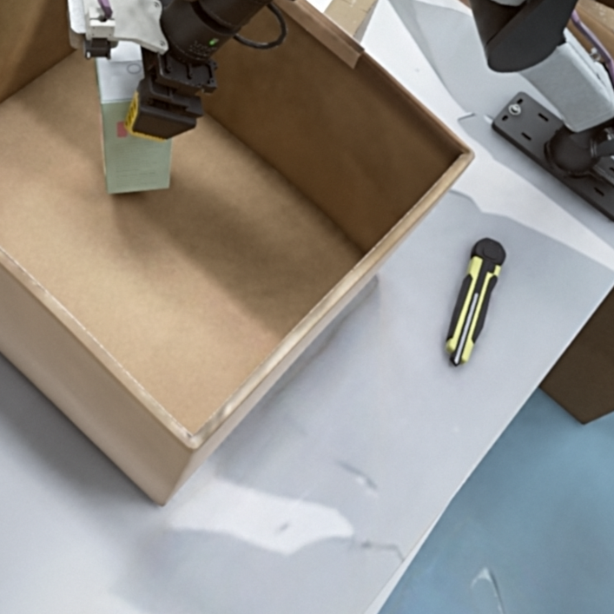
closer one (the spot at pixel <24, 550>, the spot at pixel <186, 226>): spot at pixel <24, 550>
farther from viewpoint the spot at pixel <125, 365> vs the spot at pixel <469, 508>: spot at pixel <469, 508>
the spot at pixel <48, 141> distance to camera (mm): 1002
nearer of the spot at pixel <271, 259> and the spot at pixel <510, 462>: spot at pixel <271, 259>
